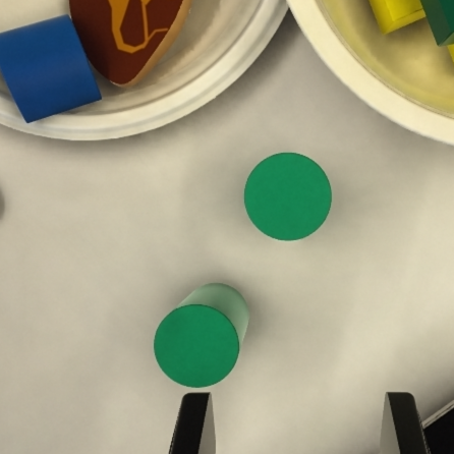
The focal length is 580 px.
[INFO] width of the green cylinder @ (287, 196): 2.8 centimetres.
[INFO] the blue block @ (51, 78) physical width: 2.9 centimetres.
